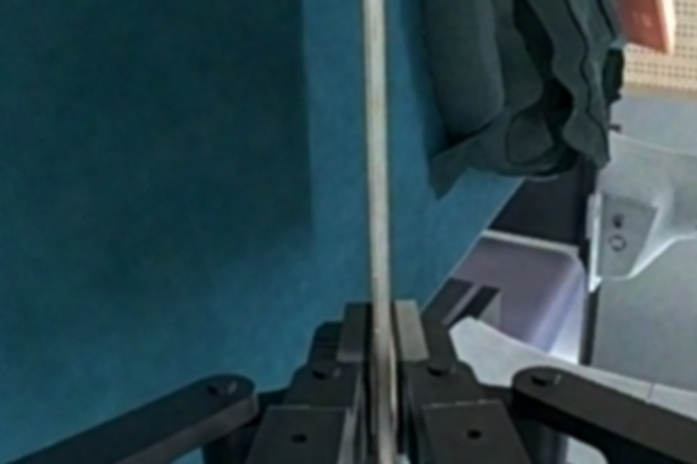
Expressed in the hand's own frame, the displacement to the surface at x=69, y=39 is 8.9 centimeters to the left, 7.8 centimeters up and 2.8 centimeters forward.
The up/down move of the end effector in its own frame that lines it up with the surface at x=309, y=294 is 3.4 centimeters down.
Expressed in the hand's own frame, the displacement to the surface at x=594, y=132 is 13.6 centimeters to the right, 3.2 centimeters up and 24.1 centimeters forward.
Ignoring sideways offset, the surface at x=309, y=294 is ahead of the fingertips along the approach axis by 13.4 centimeters.
